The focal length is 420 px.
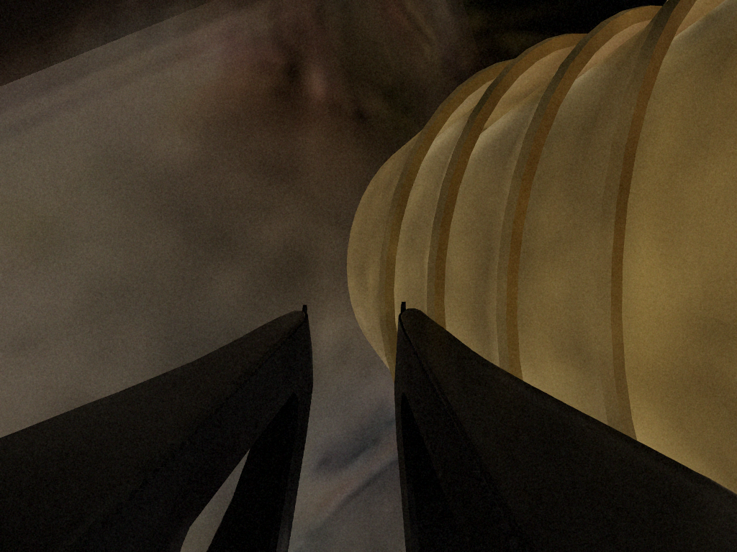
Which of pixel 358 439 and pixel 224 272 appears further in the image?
pixel 358 439

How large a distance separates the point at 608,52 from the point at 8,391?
0.148 m

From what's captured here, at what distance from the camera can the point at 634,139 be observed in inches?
2.09

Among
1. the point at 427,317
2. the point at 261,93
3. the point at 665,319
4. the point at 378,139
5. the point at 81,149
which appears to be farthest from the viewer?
the point at 378,139

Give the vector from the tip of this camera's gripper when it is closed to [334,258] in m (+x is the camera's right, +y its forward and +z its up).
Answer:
(-0.008, 0.049, 0.018)

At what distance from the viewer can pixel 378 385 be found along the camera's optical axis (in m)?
0.156

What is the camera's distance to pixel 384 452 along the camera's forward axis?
0.162 meters

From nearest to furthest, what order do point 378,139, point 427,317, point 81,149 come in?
point 427,317
point 81,149
point 378,139

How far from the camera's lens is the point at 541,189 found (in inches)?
2.74

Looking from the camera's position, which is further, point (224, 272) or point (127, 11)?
point (224, 272)

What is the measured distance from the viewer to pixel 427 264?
0.077 m

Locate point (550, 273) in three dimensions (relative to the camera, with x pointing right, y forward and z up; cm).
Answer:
(2.8, 6.5, 0.0)

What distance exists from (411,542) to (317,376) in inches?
3.27

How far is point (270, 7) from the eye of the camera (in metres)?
0.115

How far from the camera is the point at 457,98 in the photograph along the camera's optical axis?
0.307 feet

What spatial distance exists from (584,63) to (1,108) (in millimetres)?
112

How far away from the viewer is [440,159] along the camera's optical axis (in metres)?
0.090

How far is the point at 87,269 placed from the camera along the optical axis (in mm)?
100

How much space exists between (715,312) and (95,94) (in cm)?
12.1

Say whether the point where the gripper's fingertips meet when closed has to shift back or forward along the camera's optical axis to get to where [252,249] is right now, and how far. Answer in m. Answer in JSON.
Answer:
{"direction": "forward", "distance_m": 0.033}

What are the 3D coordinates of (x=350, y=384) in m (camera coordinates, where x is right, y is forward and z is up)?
(-0.006, 0.149, -0.038)

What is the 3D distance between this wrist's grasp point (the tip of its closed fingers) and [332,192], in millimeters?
61

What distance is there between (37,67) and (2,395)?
0.071m

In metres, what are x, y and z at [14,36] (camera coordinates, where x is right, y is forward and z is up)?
(-0.062, 0.074, 0.042)

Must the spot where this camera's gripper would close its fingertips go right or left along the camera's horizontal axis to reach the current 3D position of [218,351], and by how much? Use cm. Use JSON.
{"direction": "left", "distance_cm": 1.7}

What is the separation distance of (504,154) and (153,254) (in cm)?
8.7
